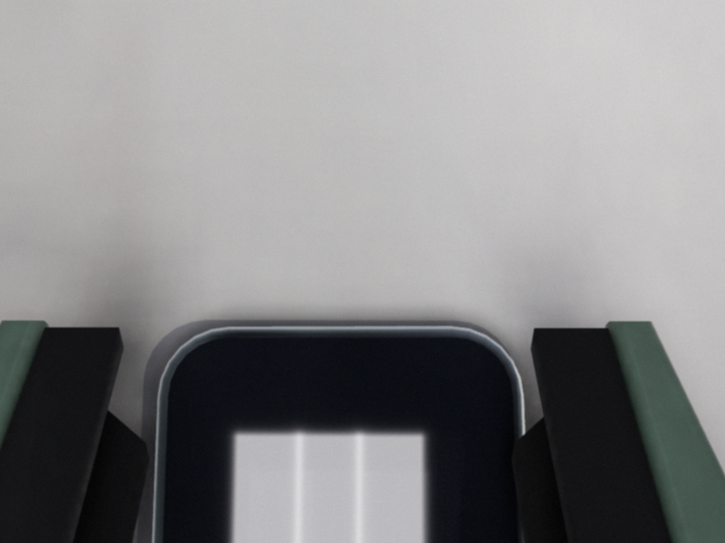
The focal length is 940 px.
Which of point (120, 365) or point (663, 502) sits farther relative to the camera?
point (120, 365)

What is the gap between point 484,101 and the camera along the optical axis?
0.143m

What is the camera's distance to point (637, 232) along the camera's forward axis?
0.139 metres

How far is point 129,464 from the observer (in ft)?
0.336

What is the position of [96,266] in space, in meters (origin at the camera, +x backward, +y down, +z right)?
(-0.137, -0.001, -0.039)

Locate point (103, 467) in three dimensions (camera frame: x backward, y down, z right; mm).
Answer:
(-98, 21, -27)

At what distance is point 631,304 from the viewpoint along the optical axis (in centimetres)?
13.7

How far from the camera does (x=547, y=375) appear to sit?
9.0cm

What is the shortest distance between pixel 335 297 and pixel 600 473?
0.062 metres

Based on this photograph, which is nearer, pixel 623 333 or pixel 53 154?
pixel 623 333

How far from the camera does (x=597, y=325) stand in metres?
0.136

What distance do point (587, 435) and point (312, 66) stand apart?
8.0 cm

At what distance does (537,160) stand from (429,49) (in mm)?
24

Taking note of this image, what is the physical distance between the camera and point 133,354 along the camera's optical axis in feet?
0.442

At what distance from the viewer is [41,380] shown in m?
0.089

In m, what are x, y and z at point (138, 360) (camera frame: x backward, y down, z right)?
(-0.135, 0.013, -0.032)

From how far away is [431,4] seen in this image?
146mm

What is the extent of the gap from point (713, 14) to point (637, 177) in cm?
2.9

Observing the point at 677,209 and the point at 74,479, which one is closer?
the point at 74,479
